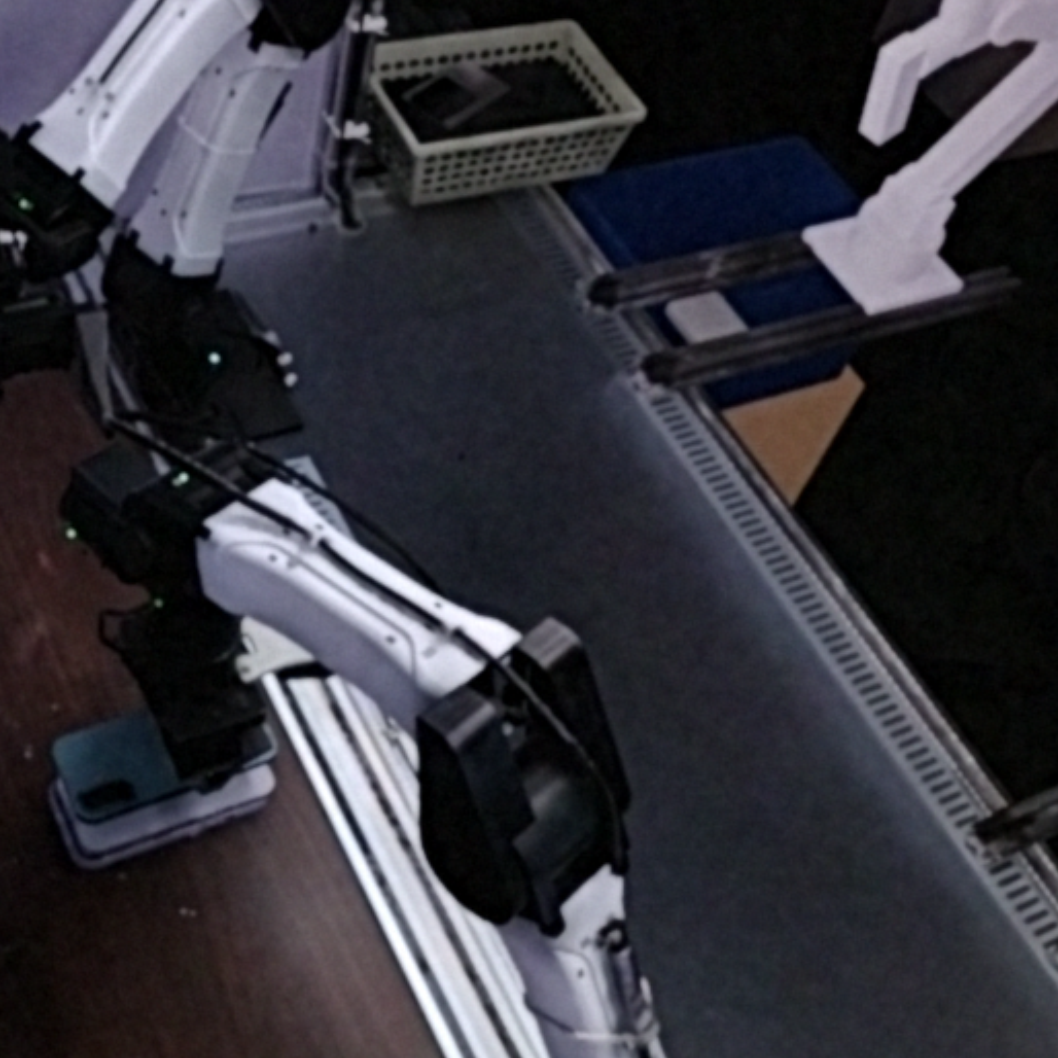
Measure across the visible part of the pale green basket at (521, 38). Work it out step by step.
Real span ≈ 17.7 cm
Edges: (491, 28), (514, 186)
Span in pixels = sqrt((514 - 491)^2 + (186 - 28)^2) = 160 px
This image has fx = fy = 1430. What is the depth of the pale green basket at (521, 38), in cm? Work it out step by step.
Distance = focal length * real span / span in pixels = 1430 * 17.7 / 160 = 158.2 cm
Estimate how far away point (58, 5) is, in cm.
119.2
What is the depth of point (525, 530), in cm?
126.1
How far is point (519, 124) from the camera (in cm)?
148.2
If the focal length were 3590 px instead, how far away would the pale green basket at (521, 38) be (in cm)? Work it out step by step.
Distance = focal length * real span / span in pixels = 3590 * 17.7 / 160 = 397.1 cm
